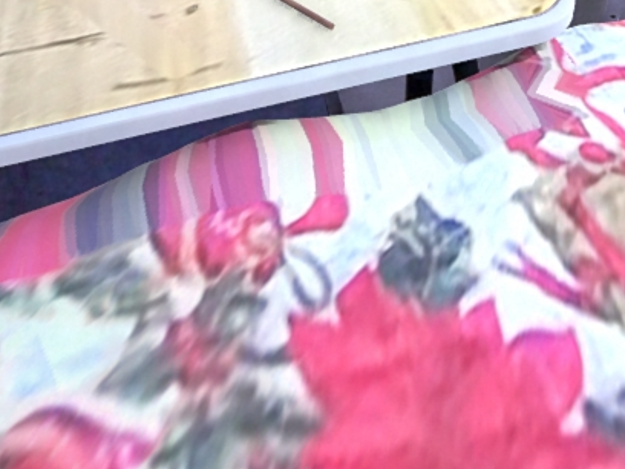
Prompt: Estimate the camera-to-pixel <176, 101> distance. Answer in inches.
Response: About 13.7 inches.

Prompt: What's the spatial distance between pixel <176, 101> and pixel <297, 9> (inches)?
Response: About 3.4 inches.

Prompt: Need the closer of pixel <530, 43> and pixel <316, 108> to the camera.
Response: Pixel <530, 43>.

